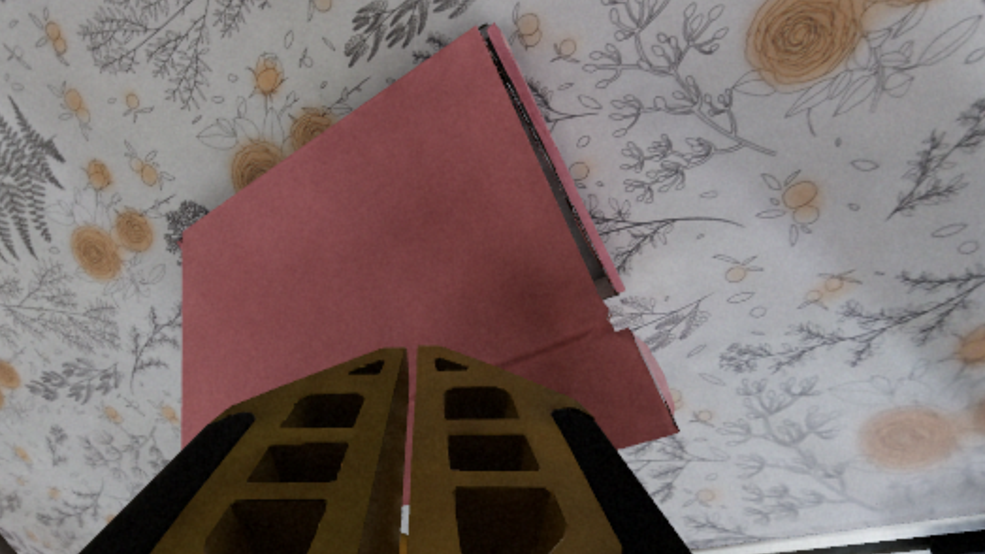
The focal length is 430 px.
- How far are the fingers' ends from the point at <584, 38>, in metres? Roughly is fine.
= 0.17
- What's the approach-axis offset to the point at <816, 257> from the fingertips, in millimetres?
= 99
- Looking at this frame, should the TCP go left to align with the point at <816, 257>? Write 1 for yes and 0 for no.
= 0
